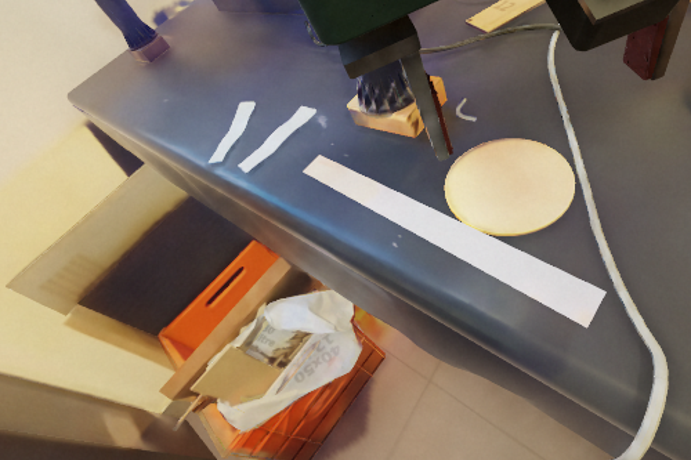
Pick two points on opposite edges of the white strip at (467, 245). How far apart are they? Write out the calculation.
Real size ≈ 20.4 cm
Endpoints: (308, 165), (596, 310)
Size in pixels = √((596 − 308)² + (310 − 165)²) = 322 px
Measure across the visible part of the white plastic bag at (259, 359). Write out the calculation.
Real size ≈ 16.3 cm
Endpoints: (243, 331), (286, 406)
Size in pixels = √((286 − 243)² + (406 − 331)²) = 86 px
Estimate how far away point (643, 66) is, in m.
0.159
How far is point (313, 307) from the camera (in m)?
0.678
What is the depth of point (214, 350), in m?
0.635
